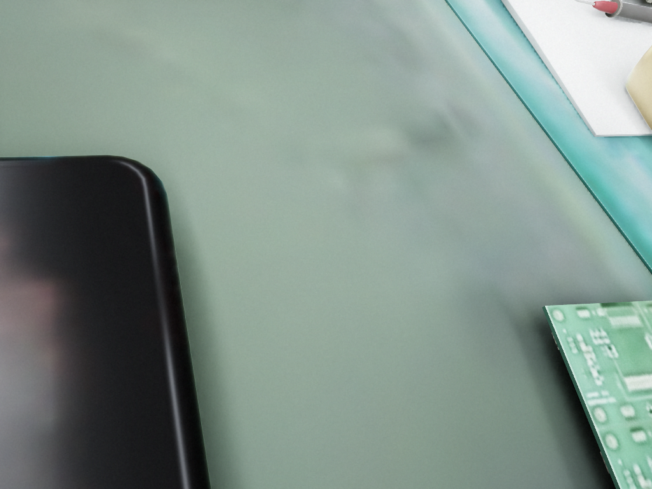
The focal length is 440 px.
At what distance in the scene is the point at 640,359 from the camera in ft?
0.531

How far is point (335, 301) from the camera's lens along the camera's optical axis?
153mm

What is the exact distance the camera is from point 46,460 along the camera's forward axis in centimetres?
8.1

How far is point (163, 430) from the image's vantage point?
0.089 metres

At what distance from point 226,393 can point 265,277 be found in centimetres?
4.0

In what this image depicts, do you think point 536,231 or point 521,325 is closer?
point 521,325

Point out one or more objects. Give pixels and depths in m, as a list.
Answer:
- red-tipped probe (612, 7): 0.329 m

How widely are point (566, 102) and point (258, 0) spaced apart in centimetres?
18.7

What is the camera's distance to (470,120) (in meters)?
0.231

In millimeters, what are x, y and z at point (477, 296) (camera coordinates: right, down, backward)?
(59, 20, -173)

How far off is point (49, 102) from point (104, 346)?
0.111m

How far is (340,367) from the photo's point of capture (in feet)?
0.465

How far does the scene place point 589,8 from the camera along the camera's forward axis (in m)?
0.336

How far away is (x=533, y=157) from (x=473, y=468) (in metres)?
0.160

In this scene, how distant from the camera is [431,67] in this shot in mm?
245

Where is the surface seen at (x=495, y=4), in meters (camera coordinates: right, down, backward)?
(0.116, -0.165, -0.304)

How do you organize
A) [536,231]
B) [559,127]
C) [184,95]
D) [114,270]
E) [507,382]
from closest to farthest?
[114,270] → [507,382] → [184,95] → [536,231] → [559,127]

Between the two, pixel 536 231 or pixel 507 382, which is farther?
pixel 536 231
